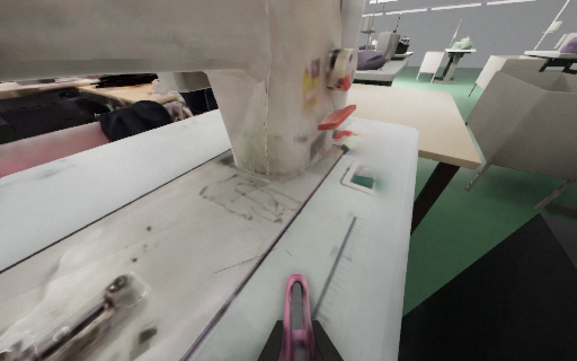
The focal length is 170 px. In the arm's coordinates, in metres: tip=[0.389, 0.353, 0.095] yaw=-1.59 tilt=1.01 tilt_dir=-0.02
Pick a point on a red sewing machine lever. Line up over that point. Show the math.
Red sewing machine lever: at (337, 122)
Where the gripper would land: (294, 330)
Error right in the image ≈ 0.051 m
Error up in the image ≈ 0.160 m
Image right, in the arm's axes = (cos(yaw), sin(yaw)) = (cos(-1.59), sin(-1.59)) = (-0.019, -1.000)
Image up, in the arm's axes = (-sin(yaw), cos(yaw)) = (1.000, -0.019)
Move = error right · image right + error up · image up = 0.051 · (-0.019, -1.000) + 0.160 · (1.000, -0.019) = (0.159, -0.054) m
Goal = tip + move = (0.389, 0.353) + (0.159, -0.054) = (0.548, 0.299) m
Distance to move = √(0.159² + (-0.054)²) = 0.168 m
Already lined up (within 0.02 m)? 0.168 ≥ 0.02, so no
